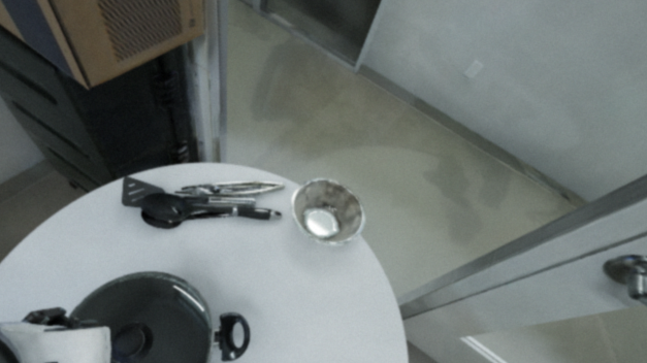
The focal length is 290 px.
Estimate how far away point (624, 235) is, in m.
0.567
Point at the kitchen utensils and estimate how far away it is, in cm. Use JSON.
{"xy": [128, 190], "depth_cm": 68.2}
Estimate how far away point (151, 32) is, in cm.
65.1
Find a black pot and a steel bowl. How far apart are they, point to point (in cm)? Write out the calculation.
Black pot: at (228, 348), depth ≈ 51.5 cm
Steel bowl: at (319, 217), depth ≈ 81.3 cm
Offset in the image plane ≈ 30.0 cm
Depth offset = 81.3 − 51.5 = 29.8 cm
Distance = √(offset in the image plane² + depth offset²) = √(30.0² + 29.8²) = 42.3 cm
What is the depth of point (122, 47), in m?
0.616
